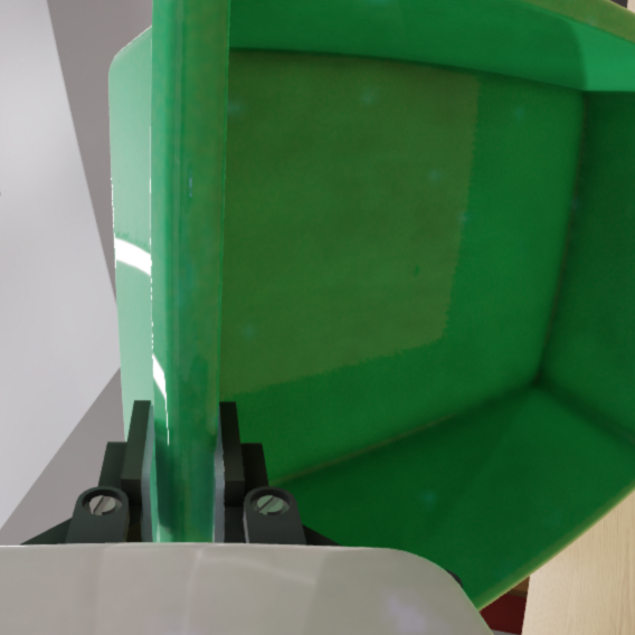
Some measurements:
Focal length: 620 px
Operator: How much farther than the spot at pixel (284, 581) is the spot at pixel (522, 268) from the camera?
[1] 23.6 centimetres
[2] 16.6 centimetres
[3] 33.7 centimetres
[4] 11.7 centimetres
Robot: 3
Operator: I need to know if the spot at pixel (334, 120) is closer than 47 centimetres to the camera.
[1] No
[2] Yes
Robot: 2
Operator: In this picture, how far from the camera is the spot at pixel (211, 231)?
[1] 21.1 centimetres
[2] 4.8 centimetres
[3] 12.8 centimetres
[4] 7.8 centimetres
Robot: 3
